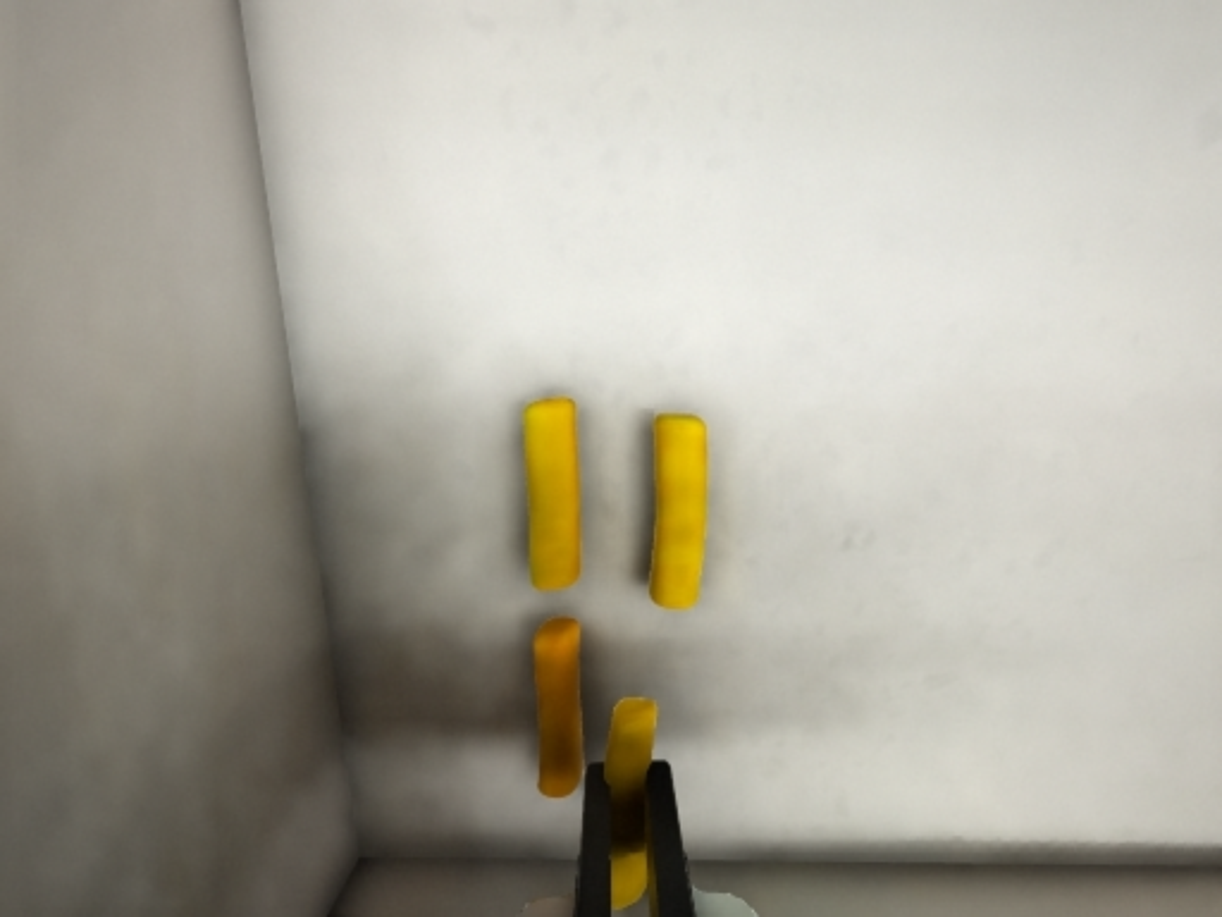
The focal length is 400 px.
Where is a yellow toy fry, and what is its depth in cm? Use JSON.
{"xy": [557, 774], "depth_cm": 11.7}
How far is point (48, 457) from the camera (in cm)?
6.4
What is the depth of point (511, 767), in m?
0.131
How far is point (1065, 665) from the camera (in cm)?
12.2
